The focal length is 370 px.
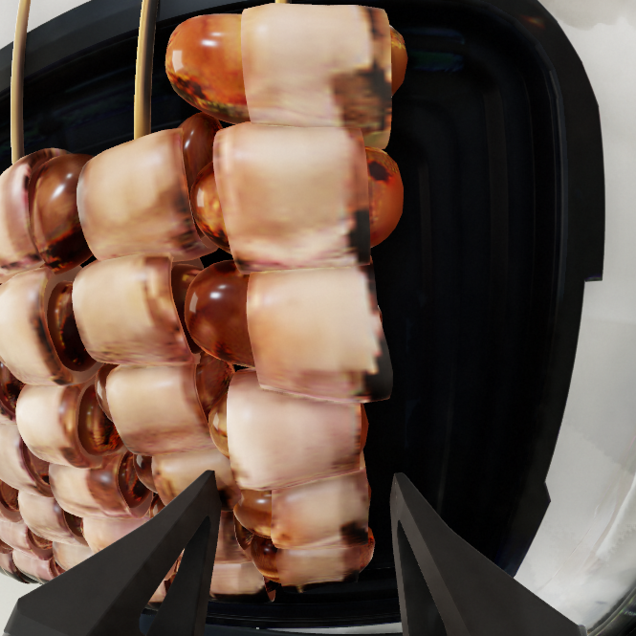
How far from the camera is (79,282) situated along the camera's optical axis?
8.5 centimetres

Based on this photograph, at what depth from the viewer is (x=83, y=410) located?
0.108 m

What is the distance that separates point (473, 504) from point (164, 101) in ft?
0.646

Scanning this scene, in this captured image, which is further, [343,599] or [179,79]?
[343,599]

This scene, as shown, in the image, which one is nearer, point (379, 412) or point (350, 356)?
point (350, 356)

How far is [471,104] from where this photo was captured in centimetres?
9.7

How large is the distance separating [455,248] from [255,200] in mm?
66

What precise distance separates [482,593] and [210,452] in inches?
3.47

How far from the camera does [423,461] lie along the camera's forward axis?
13.8 centimetres

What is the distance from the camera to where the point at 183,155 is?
0.082m

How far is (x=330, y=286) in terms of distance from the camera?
0.286 feet

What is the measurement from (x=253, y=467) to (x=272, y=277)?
5.1 centimetres

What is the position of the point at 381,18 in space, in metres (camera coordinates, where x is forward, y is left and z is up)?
(0.065, -0.014, 0.068)

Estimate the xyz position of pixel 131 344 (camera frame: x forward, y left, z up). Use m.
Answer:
(0.090, 0.049, -0.007)

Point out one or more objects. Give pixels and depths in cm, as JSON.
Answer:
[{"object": "bacon skewer", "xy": [317, 161], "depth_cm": 7.5}]

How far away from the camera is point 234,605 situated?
167mm

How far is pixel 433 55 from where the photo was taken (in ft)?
0.292

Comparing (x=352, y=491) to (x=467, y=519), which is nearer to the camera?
(x=352, y=491)
